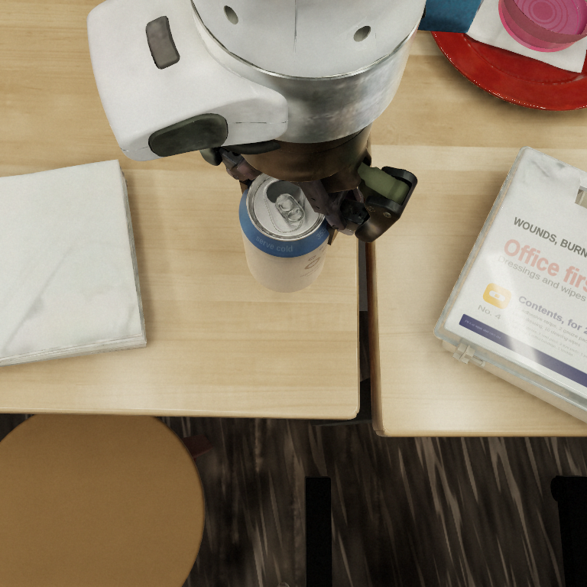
| the red plate at pixel (x=468, y=53) depth estimate | 61.5 cm |
| the spot at pixel (x=176, y=54) observed depth | 22.4 cm |
| depth of the spot at pixel (x=122, y=352) | 54.6 cm |
| the spot at pixel (x=388, y=25) camera range | 19.9 cm |
| the spot at pixel (x=162, y=458) camera depth | 83.8 cm |
| the spot at pixel (x=444, y=315) distance to camera | 52.4 cm |
| the spot at pixel (x=523, y=236) depth | 51.8 cm |
